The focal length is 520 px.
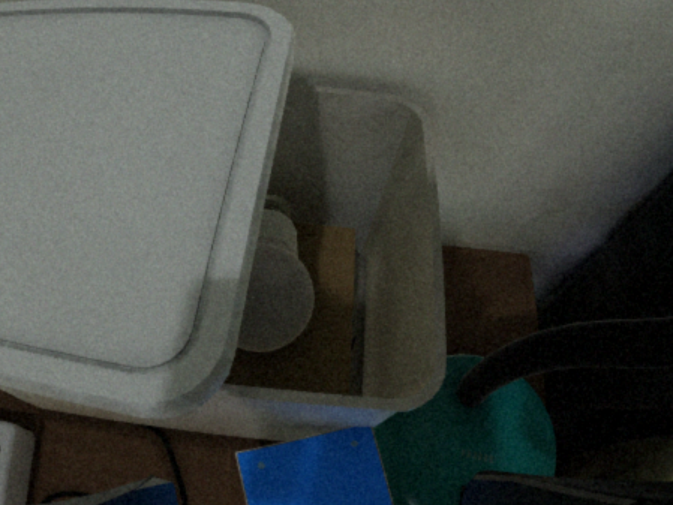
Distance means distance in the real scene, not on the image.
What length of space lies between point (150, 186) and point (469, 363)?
25.9 cm

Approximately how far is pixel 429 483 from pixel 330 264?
14.8 centimetres

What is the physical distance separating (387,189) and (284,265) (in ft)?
0.333

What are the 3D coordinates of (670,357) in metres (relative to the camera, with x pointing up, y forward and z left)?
(-0.037, 0.172, -0.131)

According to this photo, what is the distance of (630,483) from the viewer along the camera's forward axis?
6.4cm

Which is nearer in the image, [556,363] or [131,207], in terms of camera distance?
[131,207]

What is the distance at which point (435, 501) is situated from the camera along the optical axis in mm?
291

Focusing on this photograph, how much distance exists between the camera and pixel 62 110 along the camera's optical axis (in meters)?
0.162

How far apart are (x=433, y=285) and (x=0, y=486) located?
27.8 cm

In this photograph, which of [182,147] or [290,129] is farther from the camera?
[290,129]

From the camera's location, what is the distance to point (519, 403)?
0.328m

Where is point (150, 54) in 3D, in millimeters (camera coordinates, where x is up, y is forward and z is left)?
(76, 179, 68)

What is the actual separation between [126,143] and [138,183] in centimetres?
1.8

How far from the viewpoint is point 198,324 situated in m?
0.133

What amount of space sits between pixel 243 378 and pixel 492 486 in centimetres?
20.1

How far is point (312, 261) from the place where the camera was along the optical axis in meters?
0.316

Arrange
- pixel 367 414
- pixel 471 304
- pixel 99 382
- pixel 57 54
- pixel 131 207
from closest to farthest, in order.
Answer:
pixel 99 382, pixel 131 207, pixel 57 54, pixel 367 414, pixel 471 304

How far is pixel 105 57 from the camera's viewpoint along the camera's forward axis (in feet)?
0.580

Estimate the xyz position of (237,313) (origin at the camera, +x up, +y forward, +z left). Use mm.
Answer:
(-16, 135, 26)

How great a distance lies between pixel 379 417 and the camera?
22.0cm

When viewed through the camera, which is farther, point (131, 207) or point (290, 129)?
point (290, 129)

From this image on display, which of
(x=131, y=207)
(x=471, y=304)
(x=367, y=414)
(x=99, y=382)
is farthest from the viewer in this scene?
(x=471, y=304)

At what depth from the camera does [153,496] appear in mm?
82
